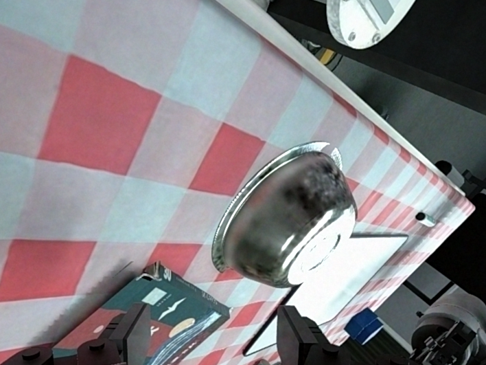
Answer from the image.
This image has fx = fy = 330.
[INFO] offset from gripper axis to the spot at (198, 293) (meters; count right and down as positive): -0.014, 0.027
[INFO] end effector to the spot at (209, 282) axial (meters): 0.127
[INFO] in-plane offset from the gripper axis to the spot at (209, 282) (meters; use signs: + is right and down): -0.004, 0.021
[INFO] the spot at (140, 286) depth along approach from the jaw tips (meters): 0.057
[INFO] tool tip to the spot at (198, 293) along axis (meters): 0.116
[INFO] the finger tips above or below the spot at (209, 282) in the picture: below
